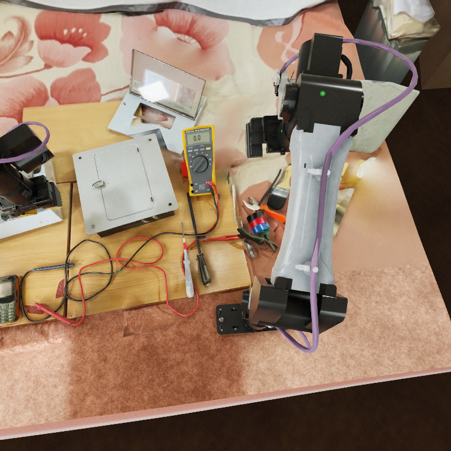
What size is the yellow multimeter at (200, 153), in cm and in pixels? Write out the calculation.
Actual span ≈ 18.7 cm
Edge pixels: (197, 126), (205, 194)
Span in pixels = √((205 - 197)² + (194 - 126)²) = 68 px
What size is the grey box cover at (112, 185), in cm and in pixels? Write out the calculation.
Actual span ≈ 24.4 cm
Edge pixels: (79, 195), (166, 170)
Span in pixels = √((166 - 79)² + (195 - 170)²) = 91 px
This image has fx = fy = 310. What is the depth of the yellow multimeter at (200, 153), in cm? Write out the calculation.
Distance from the camera = focal length × actual span / span in pixels = 310 × 18.7 / 68 = 85.2 cm
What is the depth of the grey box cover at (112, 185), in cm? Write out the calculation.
Distance from the camera = focal length × actual span / span in pixels = 310 × 24.4 / 91 = 83.1 cm
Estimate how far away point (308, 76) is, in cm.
33.7
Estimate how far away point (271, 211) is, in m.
0.86
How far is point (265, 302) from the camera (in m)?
0.32
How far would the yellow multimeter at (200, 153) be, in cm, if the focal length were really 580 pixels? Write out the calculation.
Distance from the camera = focal length × actual span / span in pixels = 580 × 18.7 / 68 = 159.5 cm
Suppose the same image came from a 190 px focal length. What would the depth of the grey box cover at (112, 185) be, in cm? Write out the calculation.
Distance from the camera = focal length × actual span / span in pixels = 190 × 24.4 / 91 = 50.9 cm
